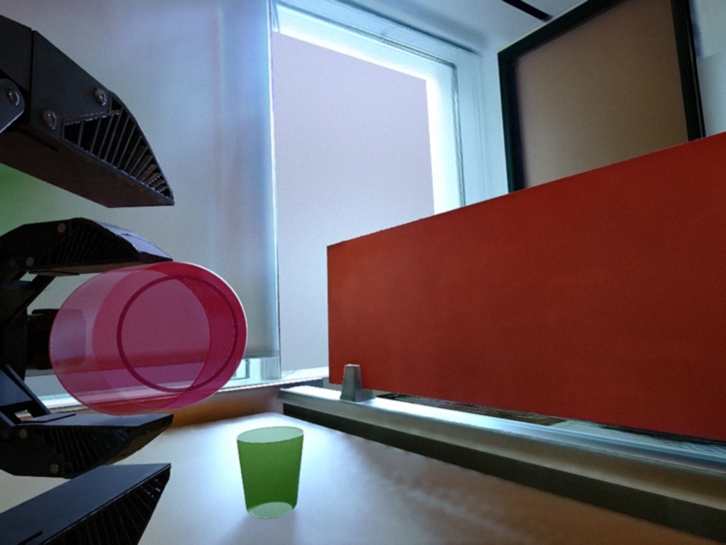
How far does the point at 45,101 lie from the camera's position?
0.365 ft

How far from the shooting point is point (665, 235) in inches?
19.94

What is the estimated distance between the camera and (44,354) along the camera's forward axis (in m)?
0.345

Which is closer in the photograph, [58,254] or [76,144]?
[76,144]

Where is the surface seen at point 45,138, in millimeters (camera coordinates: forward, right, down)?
(113, -79, -33)

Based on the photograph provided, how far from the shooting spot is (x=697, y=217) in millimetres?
483

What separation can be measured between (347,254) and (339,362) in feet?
0.769

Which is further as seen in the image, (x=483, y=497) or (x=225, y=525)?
(x=483, y=497)

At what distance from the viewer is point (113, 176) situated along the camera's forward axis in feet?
0.463

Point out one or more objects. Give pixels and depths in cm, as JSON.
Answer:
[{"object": "pink plastic cup", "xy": [164, 361], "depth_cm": 17.1}, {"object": "green plastic cup", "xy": [276, 450], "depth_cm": 49.7}]

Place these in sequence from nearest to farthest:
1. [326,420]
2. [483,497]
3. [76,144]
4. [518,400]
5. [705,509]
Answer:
[76,144], [705,509], [483,497], [518,400], [326,420]

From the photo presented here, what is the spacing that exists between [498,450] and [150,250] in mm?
544

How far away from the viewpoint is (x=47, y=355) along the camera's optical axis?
1.139 ft

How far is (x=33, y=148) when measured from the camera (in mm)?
116

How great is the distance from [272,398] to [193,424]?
195mm

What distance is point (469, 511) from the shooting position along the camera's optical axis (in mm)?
502

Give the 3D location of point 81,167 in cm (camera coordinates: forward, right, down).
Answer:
(13.3, -8.2, -3.0)

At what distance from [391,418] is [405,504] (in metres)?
0.271
